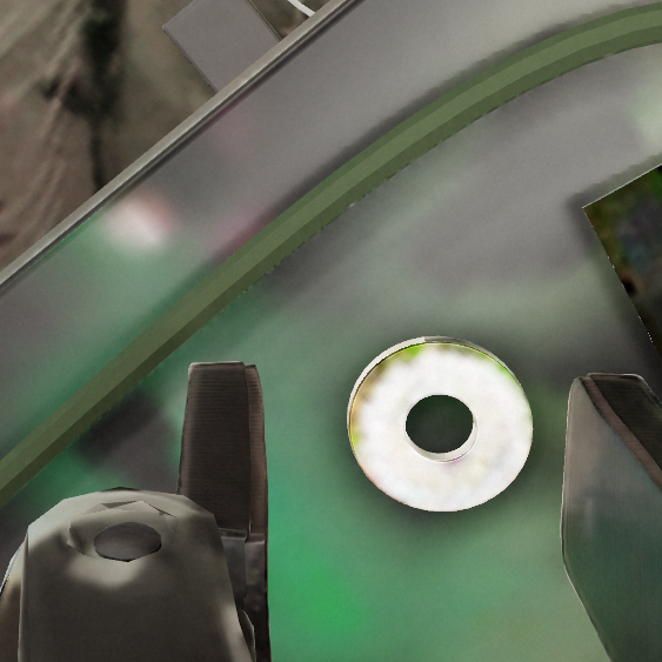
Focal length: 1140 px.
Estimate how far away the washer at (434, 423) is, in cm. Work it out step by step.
Actual size: about 2.2 cm
Edges: (346, 423), (532, 423)
Size in the image = 532 - 346 = 186 px
Depth = focal length * actual size / size in the image = 1140 * 2.2 / 186 = 13.5 cm
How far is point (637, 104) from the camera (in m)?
0.129
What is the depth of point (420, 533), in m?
0.141
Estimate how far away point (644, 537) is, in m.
0.095
